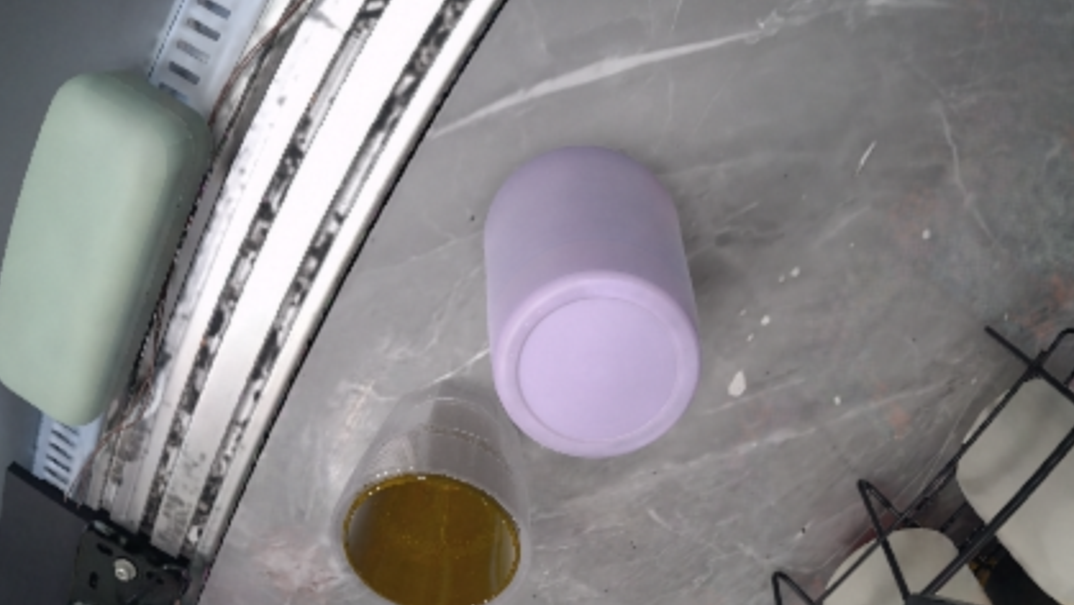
Test: the purple cup at pixel (x=570, y=237) width greater than 1 in? Return a boolean.
Answer:
True
In this image, which is closer: the purple cup at pixel (x=570, y=237) or the brown glass cup at pixel (x=416, y=547)?
Answer:
The purple cup is closest.
